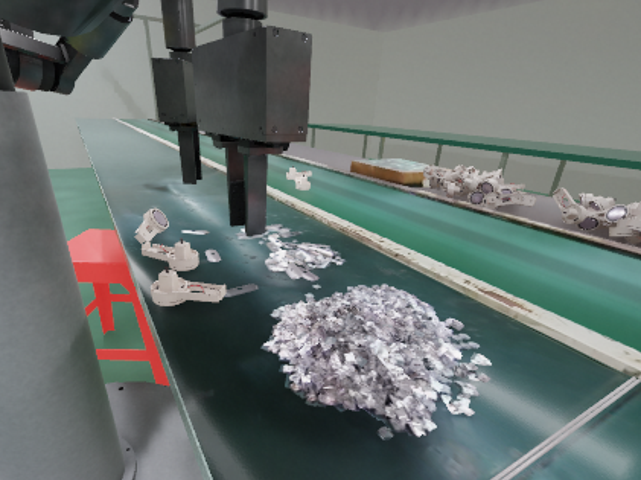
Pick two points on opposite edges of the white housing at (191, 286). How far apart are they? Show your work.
True span ≈ 9.4 cm
Edge pixels: (151, 286), (224, 286)
Span in the image = 224 - 151 = 73 px
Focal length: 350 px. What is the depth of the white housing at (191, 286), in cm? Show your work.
Distance = focal length · true span / span in the image = 350 · 9.4 / 73 = 45.1 cm
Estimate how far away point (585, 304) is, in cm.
48.5
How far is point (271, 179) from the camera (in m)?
1.218
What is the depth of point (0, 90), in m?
0.331
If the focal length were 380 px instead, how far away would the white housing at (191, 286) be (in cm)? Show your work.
Distance = focal length · true span / span in the image = 380 · 9.4 / 73 = 48.9 cm
